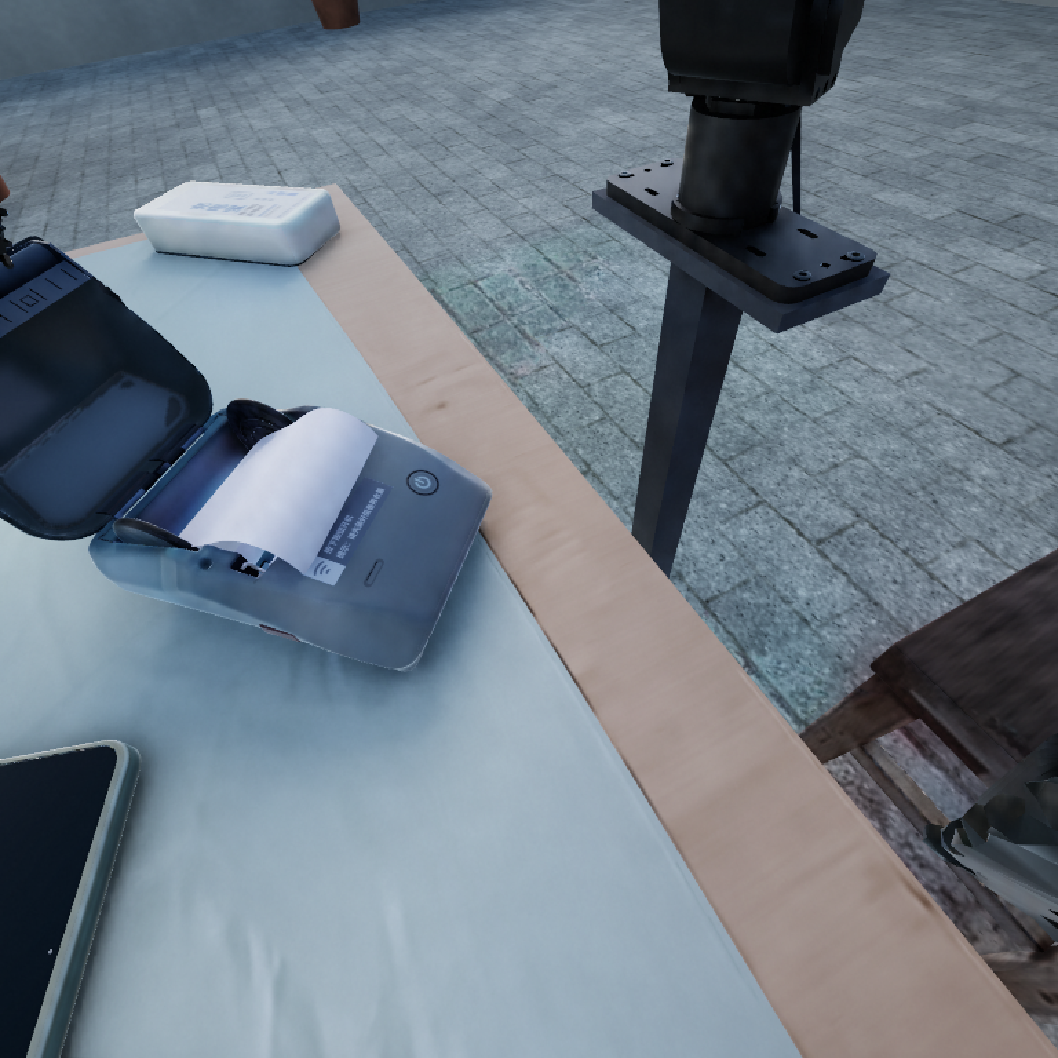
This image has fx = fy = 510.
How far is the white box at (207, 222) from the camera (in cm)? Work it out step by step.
Actual size: about 15.2 cm
Edge pixels: (135, 218), (339, 230)
Apparent size = sqrt((339 - 135)^2 + (230 - 218)^2) = 204 px
Depth = focal length * actual size / apparent size = 510 * 15.2 / 204 = 38.0 cm
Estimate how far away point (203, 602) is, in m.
0.16
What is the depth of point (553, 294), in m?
1.31
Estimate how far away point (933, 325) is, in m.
1.11
